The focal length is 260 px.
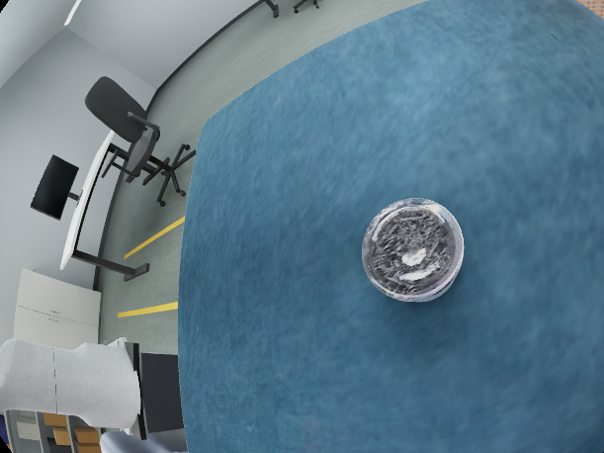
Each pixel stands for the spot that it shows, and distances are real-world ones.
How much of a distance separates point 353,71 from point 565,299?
309 millimetres

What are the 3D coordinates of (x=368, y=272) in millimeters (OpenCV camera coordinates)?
(37, 25, 137)

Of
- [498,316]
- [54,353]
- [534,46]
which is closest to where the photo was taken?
[498,316]

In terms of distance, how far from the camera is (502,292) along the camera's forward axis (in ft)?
0.410

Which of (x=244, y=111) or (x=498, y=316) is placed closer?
(x=498, y=316)

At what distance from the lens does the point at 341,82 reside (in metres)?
0.272

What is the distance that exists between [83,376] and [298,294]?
36.1cm

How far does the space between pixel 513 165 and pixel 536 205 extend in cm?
3.5

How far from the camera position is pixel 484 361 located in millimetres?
116

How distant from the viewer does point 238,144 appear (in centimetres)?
34.0

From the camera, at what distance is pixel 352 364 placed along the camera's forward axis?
0.164m

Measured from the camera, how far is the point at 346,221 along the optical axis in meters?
0.208

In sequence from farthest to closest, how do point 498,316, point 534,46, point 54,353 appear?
point 54,353 → point 534,46 → point 498,316

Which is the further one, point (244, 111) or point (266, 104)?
point (244, 111)

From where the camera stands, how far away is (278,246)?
238 mm

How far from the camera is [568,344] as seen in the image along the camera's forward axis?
0.085 metres

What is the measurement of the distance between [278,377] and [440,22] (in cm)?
43.6

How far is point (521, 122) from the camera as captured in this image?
0.471 feet

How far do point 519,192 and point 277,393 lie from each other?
0.246 m

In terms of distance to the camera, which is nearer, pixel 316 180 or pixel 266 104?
pixel 316 180

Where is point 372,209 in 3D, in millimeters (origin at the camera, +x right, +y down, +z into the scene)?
(56, -14, 198)

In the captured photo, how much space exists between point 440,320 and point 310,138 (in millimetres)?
213

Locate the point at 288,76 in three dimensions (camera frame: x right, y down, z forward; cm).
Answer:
(-2.2, -22.4, 34.1)
